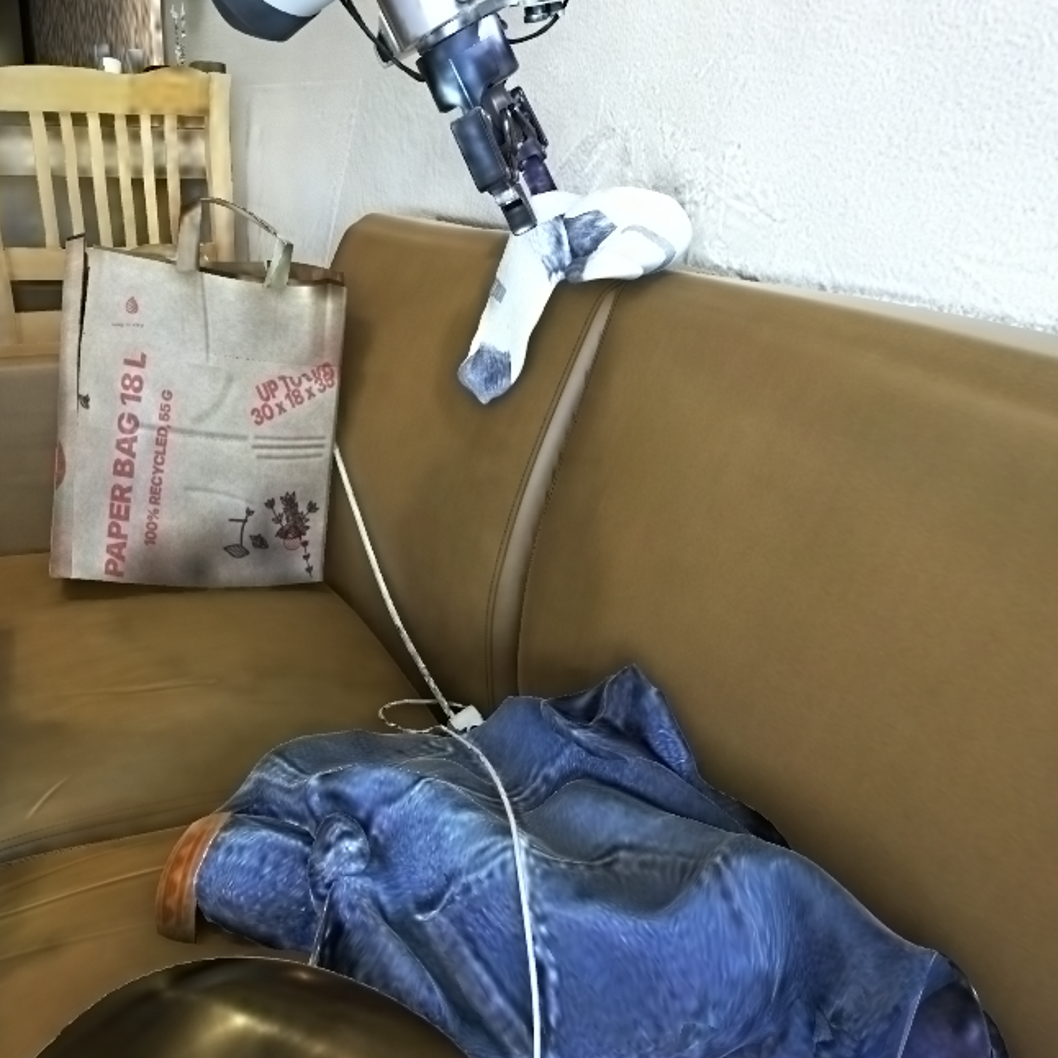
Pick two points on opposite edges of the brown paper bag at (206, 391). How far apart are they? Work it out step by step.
Actual span ~ 29.8 cm
Edges: (59, 384), (338, 398)
Span in the image = sqrt((338 - 59)**2 + (398 - 384)**2) = 279 px
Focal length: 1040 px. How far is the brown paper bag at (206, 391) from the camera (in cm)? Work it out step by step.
Distance from the camera = focal length * actual span / span in the image = 1040 * 29.8 / 279 = 111.1 cm
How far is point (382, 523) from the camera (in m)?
1.095
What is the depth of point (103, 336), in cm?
107.0
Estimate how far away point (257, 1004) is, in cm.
51.9
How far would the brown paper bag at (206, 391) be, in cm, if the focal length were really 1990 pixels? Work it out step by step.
Distance from the camera = focal length * actual span / span in the image = 1990 * 29.8 / 279 = 212.6 cm
